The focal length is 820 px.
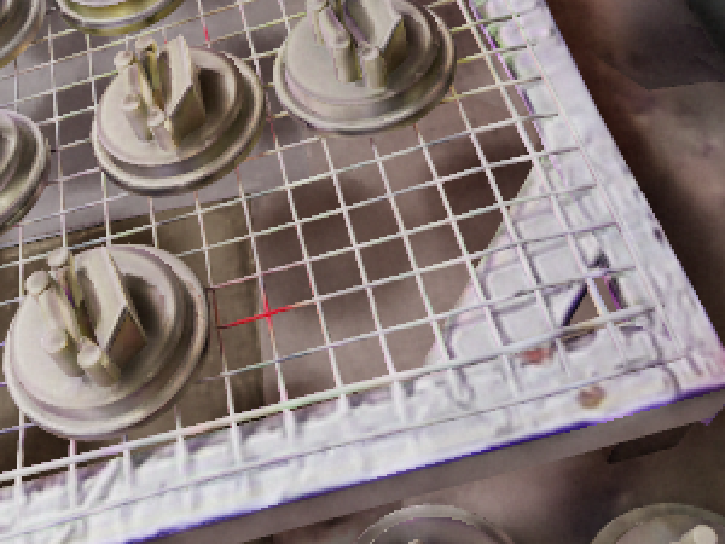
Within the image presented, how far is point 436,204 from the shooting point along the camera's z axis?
0.343 meters

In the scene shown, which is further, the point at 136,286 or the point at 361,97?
the point at 361,97

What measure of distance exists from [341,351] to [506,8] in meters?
0.144

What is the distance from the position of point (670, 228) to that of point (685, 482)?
3.95 inches

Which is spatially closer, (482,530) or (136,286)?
(136,286)

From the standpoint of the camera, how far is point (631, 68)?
1.213ft

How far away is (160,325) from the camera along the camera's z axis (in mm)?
245

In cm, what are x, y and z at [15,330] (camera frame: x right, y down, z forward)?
(-10.8, 1.8, 25.0)

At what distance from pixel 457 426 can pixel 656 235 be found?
0.285 ft

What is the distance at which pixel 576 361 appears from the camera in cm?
23.8

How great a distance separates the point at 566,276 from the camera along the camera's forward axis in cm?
25.2

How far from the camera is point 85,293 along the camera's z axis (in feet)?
0.795

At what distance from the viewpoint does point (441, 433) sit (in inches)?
9.10

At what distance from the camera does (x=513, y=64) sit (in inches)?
11.69

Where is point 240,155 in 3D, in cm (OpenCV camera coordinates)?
(-4.3, -4.1, 28.4)

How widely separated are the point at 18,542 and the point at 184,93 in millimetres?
148
